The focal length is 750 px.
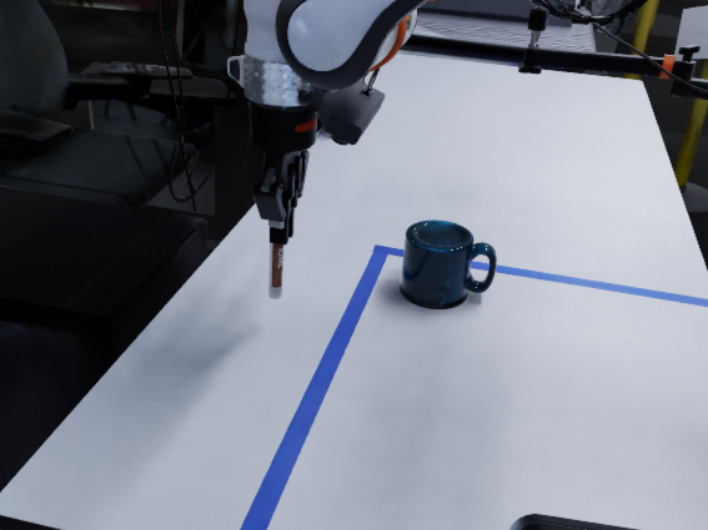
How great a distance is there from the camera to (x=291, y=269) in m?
1.121

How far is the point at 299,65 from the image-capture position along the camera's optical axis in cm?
67.2

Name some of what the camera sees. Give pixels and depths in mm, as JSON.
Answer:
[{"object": "dark teal cup", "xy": [423, 278], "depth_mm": 1027}, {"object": "marker", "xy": [276, 284], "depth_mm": 948}]

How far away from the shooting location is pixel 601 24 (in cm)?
79.5

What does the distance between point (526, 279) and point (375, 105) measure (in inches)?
16.74

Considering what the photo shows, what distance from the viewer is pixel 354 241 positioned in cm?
121.0

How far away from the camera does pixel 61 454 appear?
774mm

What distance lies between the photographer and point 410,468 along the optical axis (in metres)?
0.779

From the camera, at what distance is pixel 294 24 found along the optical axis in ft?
2.145

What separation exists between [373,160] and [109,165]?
2.773 feet

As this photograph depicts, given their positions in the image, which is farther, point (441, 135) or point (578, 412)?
point (441, 135)

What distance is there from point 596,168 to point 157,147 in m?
1.214

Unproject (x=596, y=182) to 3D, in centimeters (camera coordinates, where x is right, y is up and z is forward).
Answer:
(47.9, 16.3, 147.2)

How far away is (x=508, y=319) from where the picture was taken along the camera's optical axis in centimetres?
103.0

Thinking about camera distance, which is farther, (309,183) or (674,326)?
(309,183)

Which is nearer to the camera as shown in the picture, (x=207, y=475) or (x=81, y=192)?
(x=207, y=475)

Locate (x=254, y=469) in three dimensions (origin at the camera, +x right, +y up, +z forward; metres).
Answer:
(-0.102, -0.209, 0.768)

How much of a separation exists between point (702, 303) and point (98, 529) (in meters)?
0.865
